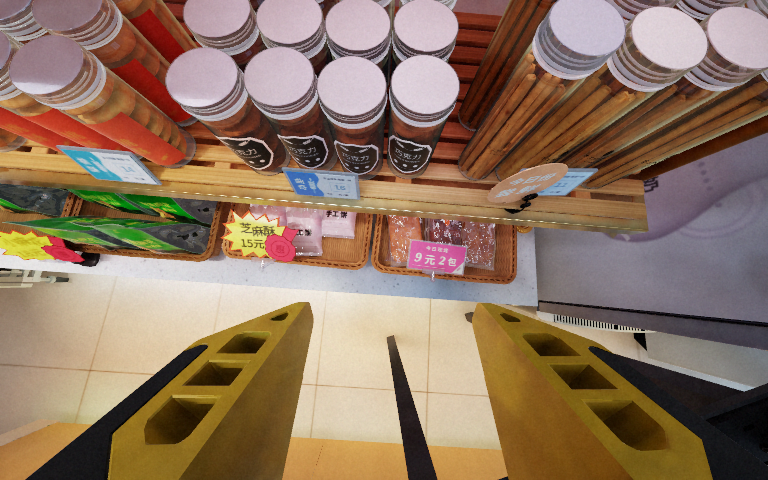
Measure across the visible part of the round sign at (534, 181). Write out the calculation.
True span: about 9.6 cm
Endpoints: (500, 202), (564, 164)
Span in pixels = sqrt((564 - 500)^2 + (202 - 164)^2) = 74 px
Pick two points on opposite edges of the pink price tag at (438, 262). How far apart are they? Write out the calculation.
True span: about 14.5 cm
Endpoints: (408, 258), (464, 266)
Span in pixels = sqrt((464 - 408)^2 + (266 - 258)^2) = 57 px
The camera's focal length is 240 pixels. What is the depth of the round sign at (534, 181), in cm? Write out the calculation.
Depth = focal length * true span / span in pixels = 240 * 9.6 / 74 = 31.1 cm
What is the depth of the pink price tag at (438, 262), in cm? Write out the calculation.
Depth = focal length * true span / span in pixels = 240 * 14.5 / 57 = 61.1 cm
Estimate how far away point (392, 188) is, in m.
0.355
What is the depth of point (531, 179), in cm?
27.7
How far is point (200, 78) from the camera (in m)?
0.218
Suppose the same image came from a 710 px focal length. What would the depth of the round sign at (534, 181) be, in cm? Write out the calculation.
Depth = focal length * true span / span in pixels = 710 * 9.6 / 74 = 92.1 cm
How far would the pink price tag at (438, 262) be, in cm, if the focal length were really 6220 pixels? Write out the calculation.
Depth = focal length * true span / span in pixels = 6220 * 14.5 / 57 = 1582.3 cm
